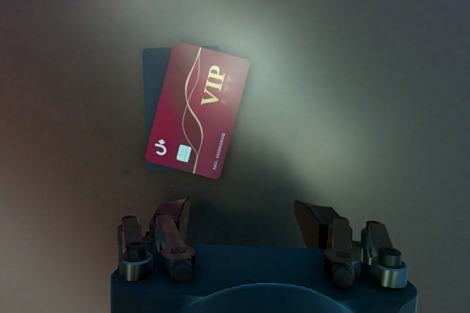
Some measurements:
**Question:** In camera terms, does the TCP go up or down to point at the dark card at x=155, y=82? Tell me briefly.
**Answer:** Shift up, then it points at the dark card at x=155, y=82.

**Question:** Report the distance the spot at x=79, y=29 lies ahead of the fingertips along the gripper's heading. Tell me briefly.
**Answer:** That'd be 4.0 cm.

**Question:** Is the red vip card at x=206, y=87 further left than the gripper is?
**Answer:** Yes

**Question:** Sideways and up-down adjustment to point the claw at the spot at x=310, y=19? Tell me briefly.
**Answer:** That's 4.8 cm to the right and 11.7 cm up.

**Question:** distance left right from fingers to the dark card at x=155, y=82? Tell me briefly.
**Answer:** 5.9 cm to the left.

**Question:** How far is it, along the gripper's heading, from the fingertips to the dark card at x=155, y=82? Tell me briefly.
**Answer:** That'd be 3.8 cm.

**Question:** how much to nudge the hand left or right for the spot at x=79, y=29
Tell me briefly.
**Answer:** Just about 11.2 cm to the left.

